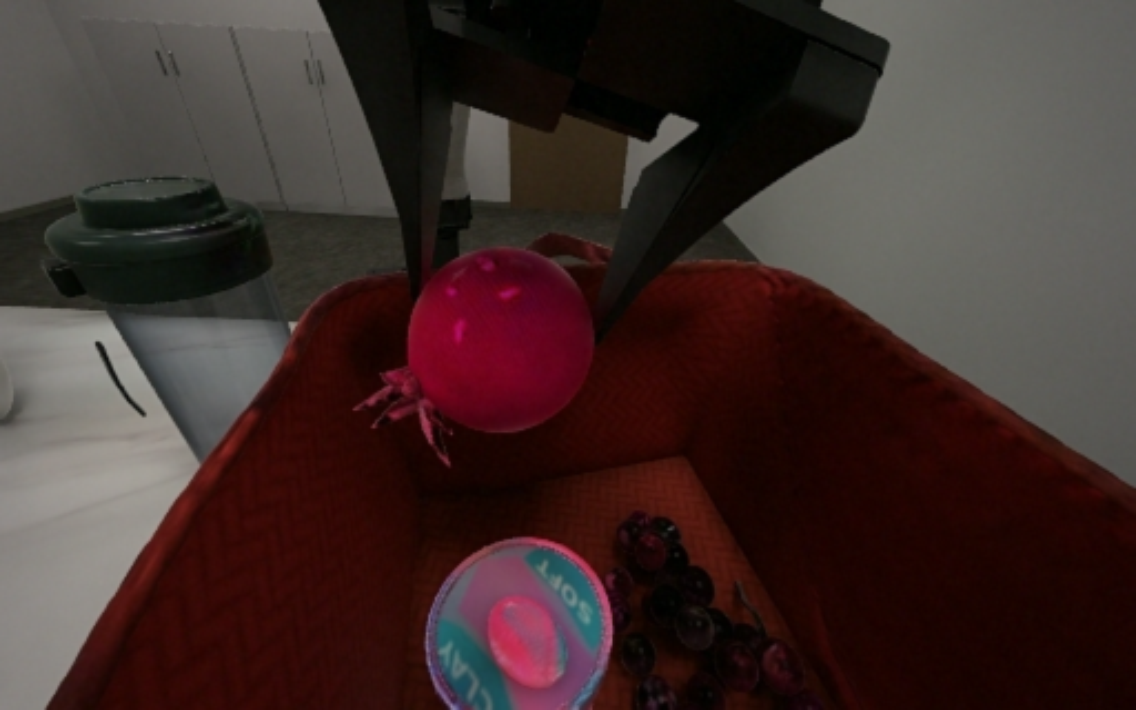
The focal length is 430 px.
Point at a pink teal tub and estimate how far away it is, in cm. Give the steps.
Position in the image: (513, 657)
Opposite edges: (428, 623), (611, 623)
Size in the image = 611 - 428 = 183 px
Actual size: about 6.7 cm
Depth = focal length * actual size / size in the image = 430 * 6.7 / 183 = 15.7 cm
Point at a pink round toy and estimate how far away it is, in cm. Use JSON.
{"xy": [484, 325], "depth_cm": 14.3}
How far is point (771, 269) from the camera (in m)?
0.261
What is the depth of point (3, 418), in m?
0.358
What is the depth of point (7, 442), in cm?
33.7
